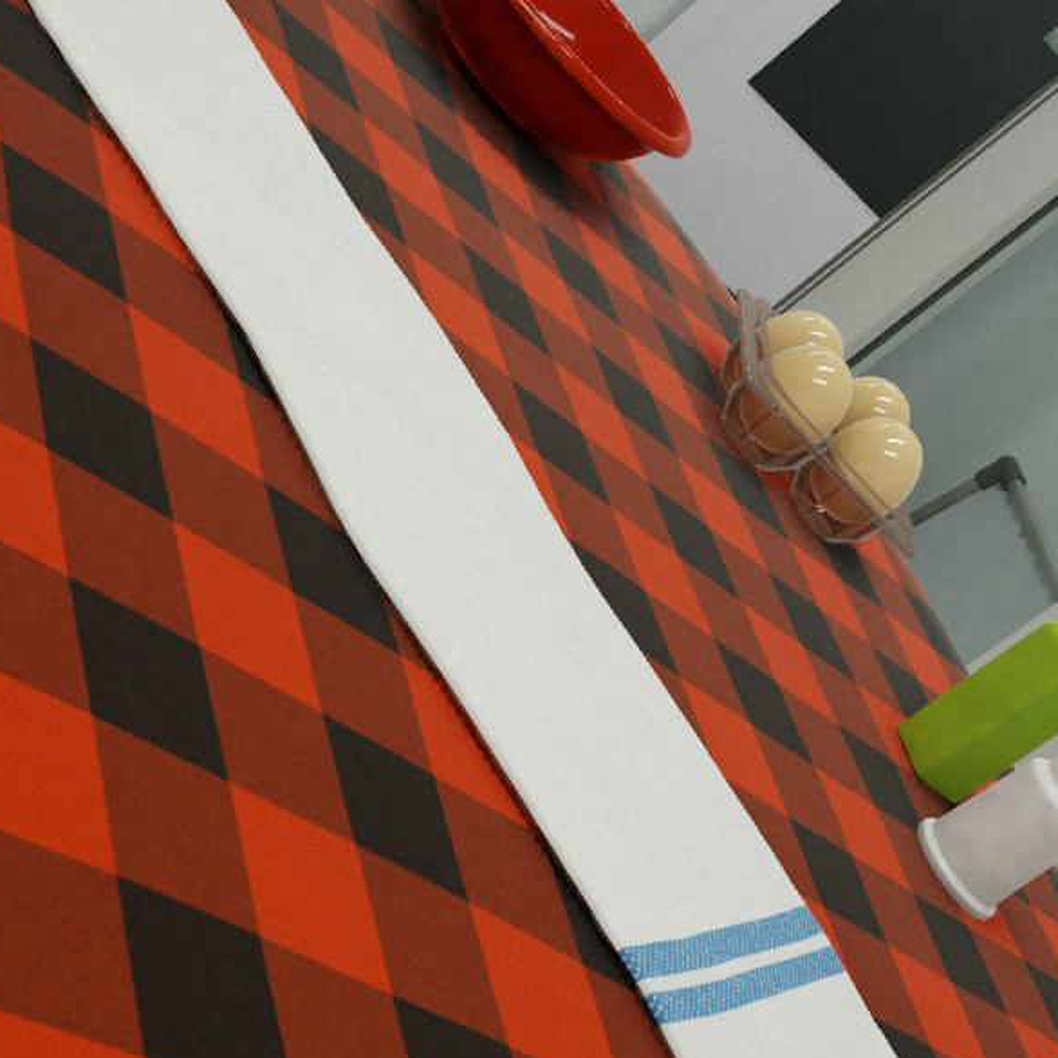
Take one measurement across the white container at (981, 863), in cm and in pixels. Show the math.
True size: about 3.7 cm
Edges: (995, 783), (1056, 862)
Apparent size = sqrt((1056 - 995)^2 + (862 - 783)^2) = 100 px
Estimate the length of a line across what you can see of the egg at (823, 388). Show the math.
True size: about 3.7 cm
Edges: (788, 348), (844, 411)
Apparent size = sqrt((844 - 788)^2 + (411 - 348)^2) = 84 px
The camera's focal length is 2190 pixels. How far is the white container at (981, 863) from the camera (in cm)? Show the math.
Distance from the camera = focal length * true size / apparent size = 2190 * 3.7 / 100 = 81.0 cm
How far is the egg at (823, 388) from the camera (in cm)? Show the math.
Distance from the camera = focal length * true size / apparent size = 2190 * 3.7 / 84 = 96.5 cm
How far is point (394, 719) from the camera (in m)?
0.56
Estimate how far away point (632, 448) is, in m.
0.86
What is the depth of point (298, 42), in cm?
84.1
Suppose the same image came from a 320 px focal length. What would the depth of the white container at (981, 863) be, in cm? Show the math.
Distance from the camera = focal length * true size / apparent size = 320 * 3.7 / 100 = 11.8 cm
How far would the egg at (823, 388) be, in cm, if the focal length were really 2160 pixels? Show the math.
Distance from the camera = focal length * true size / apparent size = 2160 * 3.7 / 84 = 95.1 cm
